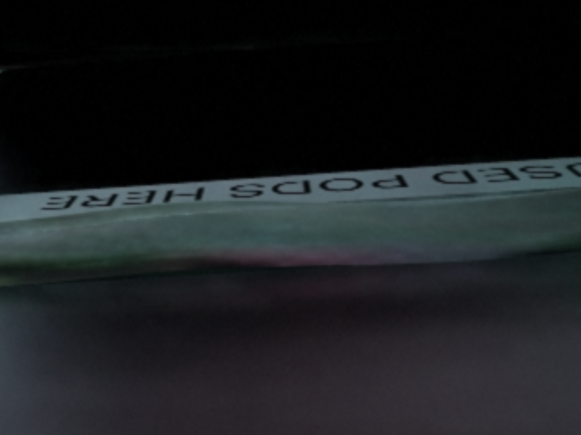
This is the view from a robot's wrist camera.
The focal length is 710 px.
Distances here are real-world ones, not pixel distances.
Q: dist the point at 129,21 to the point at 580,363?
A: 51.1 cm
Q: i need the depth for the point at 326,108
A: 13.7 cm
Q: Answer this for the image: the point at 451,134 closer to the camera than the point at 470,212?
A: no
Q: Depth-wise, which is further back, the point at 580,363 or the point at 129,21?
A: the point at 129,21
